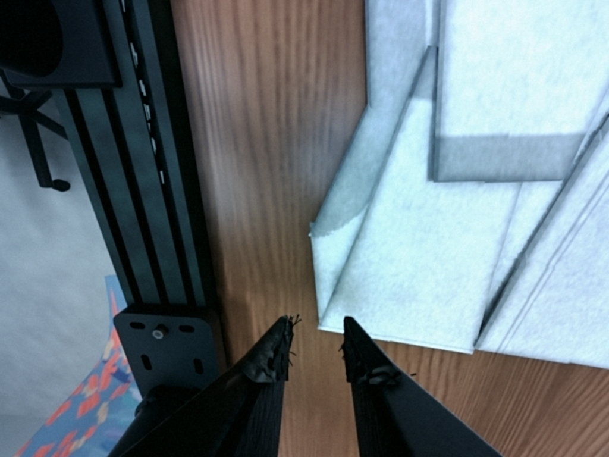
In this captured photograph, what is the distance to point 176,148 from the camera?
101 millimetres

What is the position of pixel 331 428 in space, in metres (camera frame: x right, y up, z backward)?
(0.028, -0.209, -0.193)

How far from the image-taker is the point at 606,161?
0.317ft

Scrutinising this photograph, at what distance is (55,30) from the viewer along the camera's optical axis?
0.081m

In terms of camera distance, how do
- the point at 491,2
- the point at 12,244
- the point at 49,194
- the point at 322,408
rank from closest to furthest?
the point at 491,2 < the point at 322,408 < the point at 49,194 < the point at 12,244

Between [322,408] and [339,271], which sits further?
[322,408]

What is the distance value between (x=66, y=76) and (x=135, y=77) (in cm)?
3.1

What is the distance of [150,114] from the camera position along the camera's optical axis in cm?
10.1

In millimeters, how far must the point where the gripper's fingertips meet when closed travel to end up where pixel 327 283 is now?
48

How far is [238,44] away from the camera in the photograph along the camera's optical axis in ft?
0.321

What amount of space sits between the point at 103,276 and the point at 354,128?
1556 mm

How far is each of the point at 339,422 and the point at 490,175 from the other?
252mm

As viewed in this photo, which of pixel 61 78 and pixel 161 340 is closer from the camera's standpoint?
pixel 61 78

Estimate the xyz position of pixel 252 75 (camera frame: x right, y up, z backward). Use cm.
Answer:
(-2.9, 8.4, -10.2)

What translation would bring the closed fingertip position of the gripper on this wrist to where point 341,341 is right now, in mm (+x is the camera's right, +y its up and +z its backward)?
(26, -49, -69)

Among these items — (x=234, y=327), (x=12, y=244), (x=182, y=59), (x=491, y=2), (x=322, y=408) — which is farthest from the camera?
(x=12, y=244)

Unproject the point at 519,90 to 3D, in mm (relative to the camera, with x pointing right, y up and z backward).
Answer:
(100, 64, -86)

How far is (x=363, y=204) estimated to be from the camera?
115 millimetres

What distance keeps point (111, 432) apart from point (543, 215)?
1.512 metres

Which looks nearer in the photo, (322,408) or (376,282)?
(376,282)

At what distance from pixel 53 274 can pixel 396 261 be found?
5.968 ft

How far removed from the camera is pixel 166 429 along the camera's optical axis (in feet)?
0.110

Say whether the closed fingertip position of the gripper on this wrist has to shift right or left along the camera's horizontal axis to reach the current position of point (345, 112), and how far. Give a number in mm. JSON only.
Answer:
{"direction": "right", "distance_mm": 18}

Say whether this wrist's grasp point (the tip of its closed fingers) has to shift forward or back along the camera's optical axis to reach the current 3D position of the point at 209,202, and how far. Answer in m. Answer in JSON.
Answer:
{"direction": "forward", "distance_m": 0.038}

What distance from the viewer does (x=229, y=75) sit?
102 millimetres

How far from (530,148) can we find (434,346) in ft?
0.464

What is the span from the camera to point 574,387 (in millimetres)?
158
